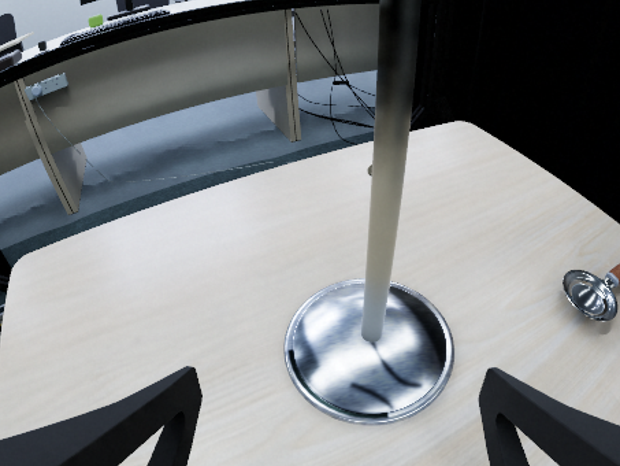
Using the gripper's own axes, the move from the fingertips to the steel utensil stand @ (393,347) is 4 centimeters to the right, 11 centimeters down and 16 centimeters forward.
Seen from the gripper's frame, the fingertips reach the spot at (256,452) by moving 6 centimeters to the left, 16 centimeters down and 8 centimeters forward.
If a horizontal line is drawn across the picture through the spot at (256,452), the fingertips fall above it.
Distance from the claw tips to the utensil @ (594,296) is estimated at 36 centimeters.
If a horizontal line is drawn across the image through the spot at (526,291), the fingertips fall below it.
